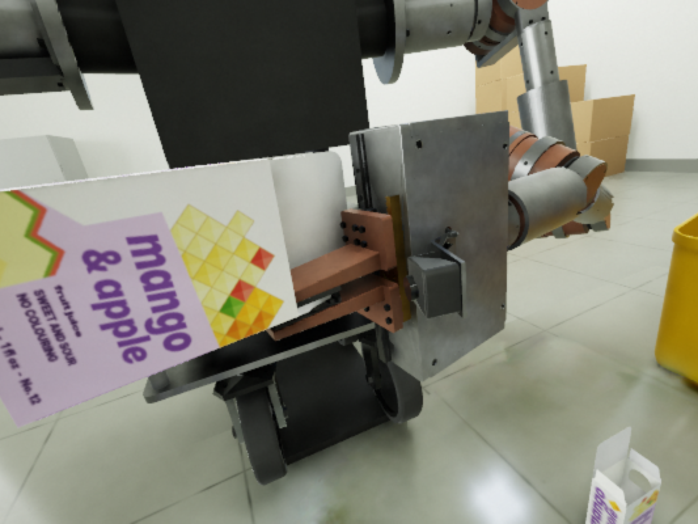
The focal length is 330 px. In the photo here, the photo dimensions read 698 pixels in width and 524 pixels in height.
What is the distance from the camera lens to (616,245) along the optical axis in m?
1.336

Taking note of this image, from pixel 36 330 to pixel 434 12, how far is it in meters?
0.614

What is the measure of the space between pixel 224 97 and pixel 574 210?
0.417m

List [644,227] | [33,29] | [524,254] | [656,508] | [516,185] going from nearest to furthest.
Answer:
[516,185], [33,29], [656,508], [524,254], [644,227]

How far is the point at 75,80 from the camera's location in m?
0.394

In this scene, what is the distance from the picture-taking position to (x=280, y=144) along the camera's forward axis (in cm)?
47.2

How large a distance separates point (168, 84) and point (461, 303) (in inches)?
17.40

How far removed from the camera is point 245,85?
0.438 m

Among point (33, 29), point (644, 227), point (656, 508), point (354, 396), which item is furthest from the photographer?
point (644, 227)

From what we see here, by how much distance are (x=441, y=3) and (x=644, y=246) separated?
134.1 cm

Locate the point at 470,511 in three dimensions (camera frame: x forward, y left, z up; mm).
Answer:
(496, -185, -376)

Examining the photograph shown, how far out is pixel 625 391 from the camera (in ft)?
2.145

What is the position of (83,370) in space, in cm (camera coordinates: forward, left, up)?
(10.6, 8.2, -3.3)

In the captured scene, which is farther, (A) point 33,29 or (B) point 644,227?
(B) point 644,227

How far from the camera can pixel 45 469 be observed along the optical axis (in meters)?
0.707

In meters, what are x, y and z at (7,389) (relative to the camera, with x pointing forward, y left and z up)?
(0.097, 0.096, -0.036)

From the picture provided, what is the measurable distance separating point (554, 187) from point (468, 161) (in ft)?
0.346

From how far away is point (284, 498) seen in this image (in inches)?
22.20

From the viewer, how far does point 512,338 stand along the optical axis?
86.9 centimetres

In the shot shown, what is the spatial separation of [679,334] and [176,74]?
974mm

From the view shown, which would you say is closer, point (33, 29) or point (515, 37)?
point (33, 29)

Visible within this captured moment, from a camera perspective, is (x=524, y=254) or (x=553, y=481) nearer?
(x=553, y=481)

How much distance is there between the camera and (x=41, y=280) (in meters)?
0.096
